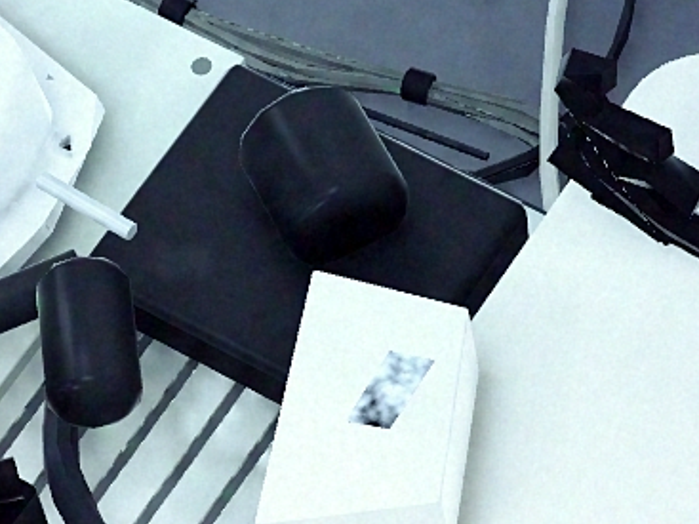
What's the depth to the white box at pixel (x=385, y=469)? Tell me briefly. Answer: Somewhere near 1.86 metres.
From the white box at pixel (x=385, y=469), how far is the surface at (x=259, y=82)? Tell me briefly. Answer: Straight line: 0.26 metres.
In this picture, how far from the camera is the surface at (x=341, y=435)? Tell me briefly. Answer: Roughly 1.87 metres.
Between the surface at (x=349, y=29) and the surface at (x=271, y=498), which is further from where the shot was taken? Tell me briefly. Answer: the surface at (x=349, y=29)
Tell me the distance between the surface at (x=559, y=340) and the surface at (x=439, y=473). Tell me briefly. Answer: About 0.11 metres, straight-line.
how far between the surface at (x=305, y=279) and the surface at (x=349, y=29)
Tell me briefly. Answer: Best guess: 1.05 metres.
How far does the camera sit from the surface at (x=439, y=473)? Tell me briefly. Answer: About 1.86 metres.
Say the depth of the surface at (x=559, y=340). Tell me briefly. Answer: Somewhere near 1.95 metres.
